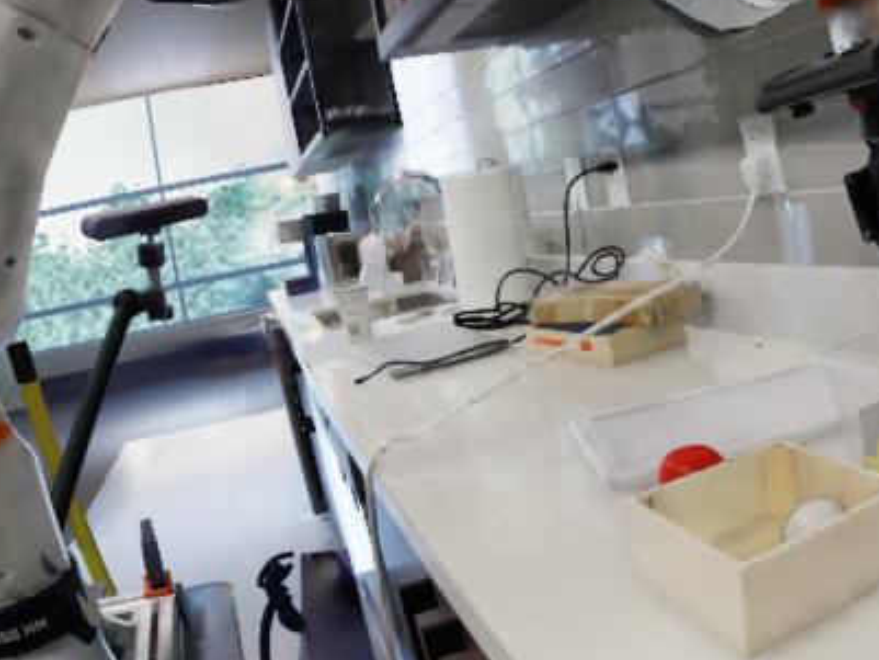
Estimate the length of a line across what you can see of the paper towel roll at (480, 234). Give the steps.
True size ~ 17.4 cm
Opposite edges: (449, 239), (520, 228)
Size in pixels = sqrt((520 - 449)**2 + (239 - 228)**2) = 72 px
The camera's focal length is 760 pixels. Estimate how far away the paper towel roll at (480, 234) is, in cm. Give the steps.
Distance = focal length * true size / size in pixels = 760 * 17.4 / 72 = 183.7 cm
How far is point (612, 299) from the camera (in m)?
1.141
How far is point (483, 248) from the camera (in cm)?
182.5
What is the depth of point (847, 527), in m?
0.382
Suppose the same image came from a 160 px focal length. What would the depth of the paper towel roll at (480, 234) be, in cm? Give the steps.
Distance = focal length * true size / size in pixels = 160 * 17.4 / 72 = 38.7 cm
